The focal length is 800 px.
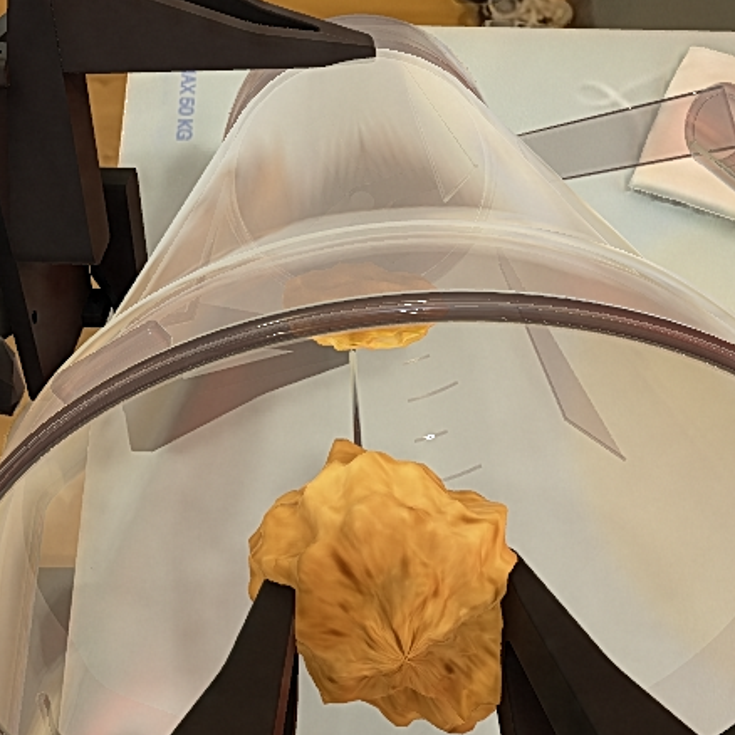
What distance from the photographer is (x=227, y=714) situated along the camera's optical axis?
0.291ft

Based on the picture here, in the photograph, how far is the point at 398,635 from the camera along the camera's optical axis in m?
0.12

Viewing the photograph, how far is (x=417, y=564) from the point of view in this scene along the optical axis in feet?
0.37

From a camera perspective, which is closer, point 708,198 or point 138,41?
point 138,41

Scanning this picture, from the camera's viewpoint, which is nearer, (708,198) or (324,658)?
(324,658)

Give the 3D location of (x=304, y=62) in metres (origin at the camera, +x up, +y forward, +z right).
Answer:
(0.077, 0.206, -0.016)

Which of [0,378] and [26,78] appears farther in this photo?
[26,78]

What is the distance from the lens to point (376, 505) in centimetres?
11.2

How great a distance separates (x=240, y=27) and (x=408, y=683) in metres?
0.16

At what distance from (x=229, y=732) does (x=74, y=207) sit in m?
0.16

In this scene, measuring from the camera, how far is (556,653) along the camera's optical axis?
0.10 meters

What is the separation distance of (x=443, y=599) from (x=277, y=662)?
30mm

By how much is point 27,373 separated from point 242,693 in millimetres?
170

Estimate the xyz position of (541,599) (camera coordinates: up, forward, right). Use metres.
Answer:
(-0.034, 0.116, 0.025)

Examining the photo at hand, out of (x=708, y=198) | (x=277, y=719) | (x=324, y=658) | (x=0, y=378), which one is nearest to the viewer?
(x=277, y=719)

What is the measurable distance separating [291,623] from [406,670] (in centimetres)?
2.2

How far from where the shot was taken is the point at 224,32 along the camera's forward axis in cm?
19.3

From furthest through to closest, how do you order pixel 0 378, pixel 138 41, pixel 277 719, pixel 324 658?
pixel 138 41 > pixel 0 378 > pixel 324 658 > pixel 277 719

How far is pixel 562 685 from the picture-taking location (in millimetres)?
99

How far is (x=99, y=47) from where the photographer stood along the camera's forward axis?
183 millimetres

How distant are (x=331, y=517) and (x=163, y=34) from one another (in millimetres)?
130

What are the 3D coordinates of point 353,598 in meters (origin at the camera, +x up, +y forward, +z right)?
(-0.034, 0.117, -0.002)

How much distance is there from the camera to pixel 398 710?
0.425ft
